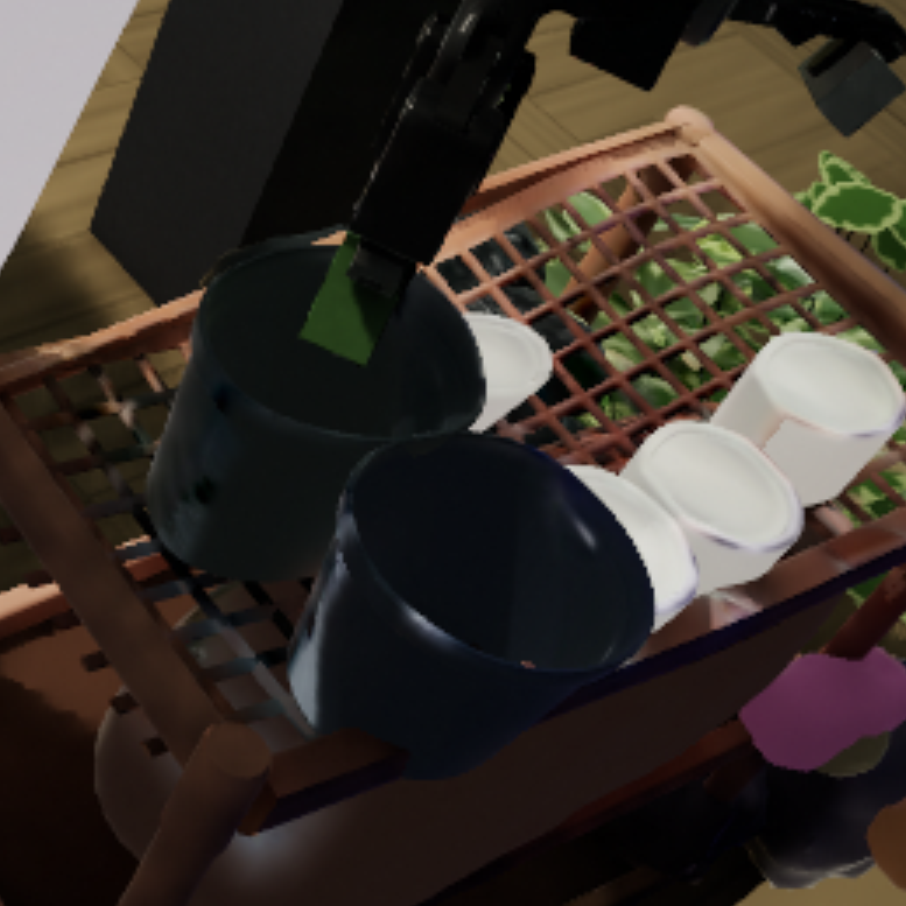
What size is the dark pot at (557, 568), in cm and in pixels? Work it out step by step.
Physical size ≈ 10.7 cm
Edge pixels: (297, 700), (592, 489)
Size in the image = √((592 − 297)² + (700 − 489)²) = 363 px
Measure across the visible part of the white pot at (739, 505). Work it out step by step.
Physical size ≈ 5.9 cm
Edge pixels: (670, 423), (765, 570)
Size in the image = √((765 − 670)² + (570 − 423)²) = 175 px
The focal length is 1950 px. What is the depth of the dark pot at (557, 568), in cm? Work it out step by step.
Distance = focal length × physical size ÷ size in the image = 1950 × 10.7 ÷ 363 = 57.5 cm
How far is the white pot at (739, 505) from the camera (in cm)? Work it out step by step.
Distance = focal length × physical size ÷ size in the image = 1950 × 5.9 ÷ 175 = 65.7 cm
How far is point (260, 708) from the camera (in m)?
0.57
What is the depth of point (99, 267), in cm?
120.4
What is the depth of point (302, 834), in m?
0.61
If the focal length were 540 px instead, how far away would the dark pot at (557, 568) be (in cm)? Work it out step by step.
Distance = focal length × physical size ÷ size in the image = 540 × 10.7 ÷ 363 = 15.9 cm
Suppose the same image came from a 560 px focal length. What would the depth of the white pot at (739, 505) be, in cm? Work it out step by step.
Distance = focal length × physical size ÷ size in the image = 560 × 5.9 ÷ 175 = 18.9 cm
